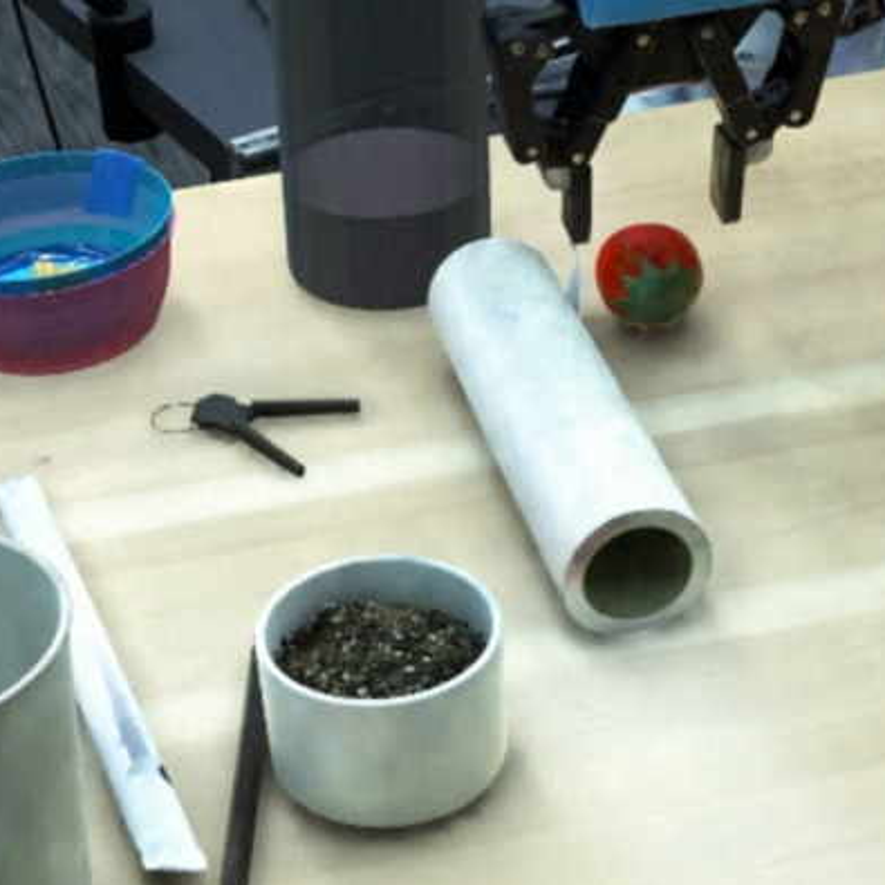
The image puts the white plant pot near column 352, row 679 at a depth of 75.9 centimetres.
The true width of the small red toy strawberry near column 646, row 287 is 4.4 centimetres.
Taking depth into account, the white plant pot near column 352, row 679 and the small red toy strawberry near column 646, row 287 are 29.2 centimetres apart.
